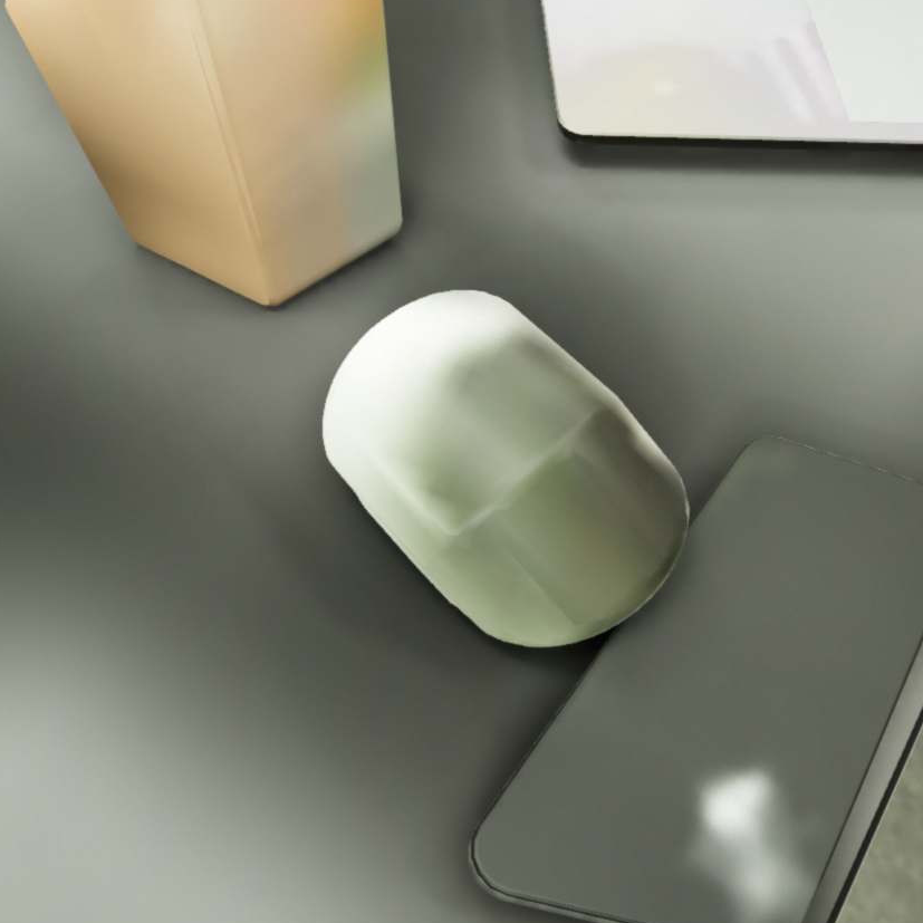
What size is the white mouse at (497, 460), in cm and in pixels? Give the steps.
Actual span: about 8.2 cm
Edges: (373, 326), (636, 610)
Apparent span = sqrt((636 - 373)^2 + (610 - 326)^2) = 387 px
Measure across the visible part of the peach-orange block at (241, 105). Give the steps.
Actual span: about 8.3 cm
Edges: (67, 121), (390, 92)
Apparent span = sqrt((390 - 67)^2 + (121 - 92)^2) = 324 px
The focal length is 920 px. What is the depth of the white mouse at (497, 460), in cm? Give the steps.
Depth = focal length * actual span / apparent span = 920 * 8.2 / 387 = 19.5 cm
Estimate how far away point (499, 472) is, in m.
0.183
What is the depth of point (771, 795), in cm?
18.5
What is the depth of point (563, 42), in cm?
29.5
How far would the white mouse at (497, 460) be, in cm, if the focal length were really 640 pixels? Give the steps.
Depth = focal length * actual span / apparent span = 640 * 8.2 / 387 = 13.6 cm
